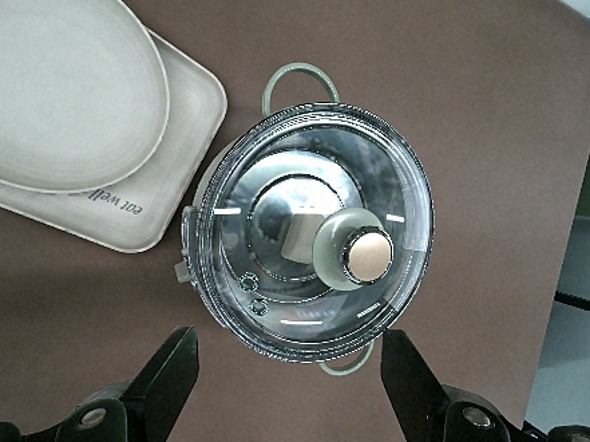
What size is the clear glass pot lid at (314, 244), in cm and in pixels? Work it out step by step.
Physical span: about 21.2 cm
Endpoints: (279, 352), (357, 117)
Apparent span = sqrt((357 - 279)^2 + (352 - 117)^2) = 248 px
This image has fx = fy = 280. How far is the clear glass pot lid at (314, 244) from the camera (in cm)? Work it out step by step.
Distance from the camera = focal length * physical span / apparent span = 280 * 21.2 / 248 = 23.9 cm
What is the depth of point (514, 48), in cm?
48.4
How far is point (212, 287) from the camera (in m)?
0.229
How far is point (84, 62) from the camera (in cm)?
27.1
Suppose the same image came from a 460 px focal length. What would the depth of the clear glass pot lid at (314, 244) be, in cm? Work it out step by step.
Distance from the camera = focal length * physical span / apparent span = 460 * 21.2 / 248 = 39.3 cm
